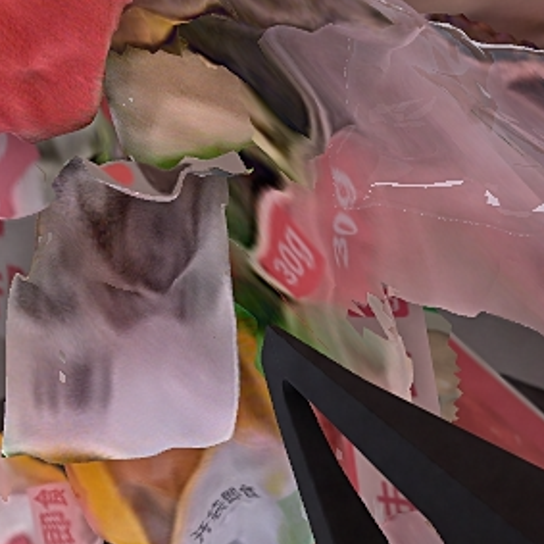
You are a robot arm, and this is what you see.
Operator: Relative to the camera, is pixel (x=352, y=239) farther off than the translucent packet located at (x=75, y=368)? (yes/no)
Robot: yes
Operator: Order pixel (x=118, y=256) and pixel (x=487, y=250) by distance to the camera: which is closest?
Robot: Pixel (x=118, y=256) is nearer the lens.
Operator: Tell me how far into the scene pixel (x=116, y=375) sits, measured from the camera.
Robot: Its depth is about 11.5cm.
Operator: Checking: how far is pixel (x=116, y=104) from my camera right now?
Robot: Depth: 11.3cm.
Operator: Is pixel (x=358, y=220) out past 36cm from the camera? (yes/no)
Robot: no
Operator: Guess how far pixel (x=231, y=70) is from the lens.
Robot: 14.4cm, roughly.
